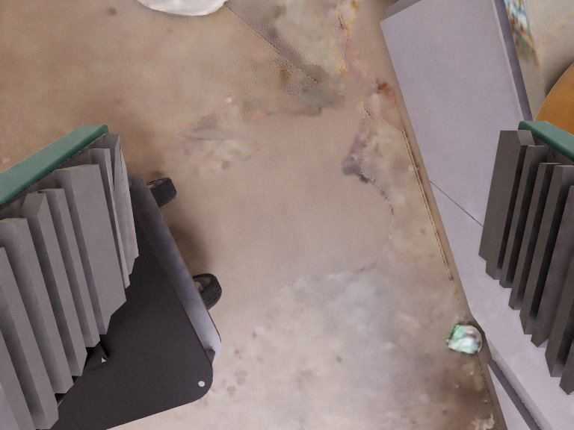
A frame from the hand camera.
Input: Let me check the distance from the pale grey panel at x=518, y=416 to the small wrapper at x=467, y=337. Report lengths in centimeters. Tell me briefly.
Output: 28.8 cm
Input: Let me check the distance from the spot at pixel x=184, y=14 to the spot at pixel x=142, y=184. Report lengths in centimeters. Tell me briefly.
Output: 42.1 cm
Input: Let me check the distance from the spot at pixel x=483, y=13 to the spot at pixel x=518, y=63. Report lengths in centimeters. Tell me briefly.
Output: 7.4 cm
